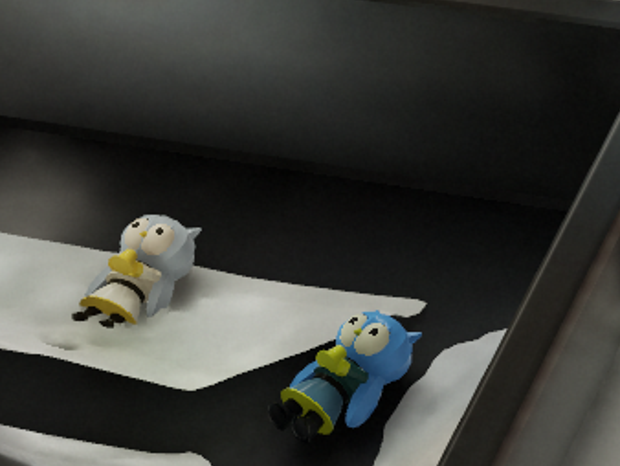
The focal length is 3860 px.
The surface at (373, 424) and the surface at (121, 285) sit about 0.1 m from each other.
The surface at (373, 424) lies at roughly 1.4 m from the camera.
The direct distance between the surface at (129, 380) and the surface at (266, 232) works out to 0.1 m.
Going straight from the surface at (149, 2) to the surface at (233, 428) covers 0.2 m.
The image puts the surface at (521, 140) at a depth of 1.5 m.
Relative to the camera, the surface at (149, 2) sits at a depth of 1.5 m.
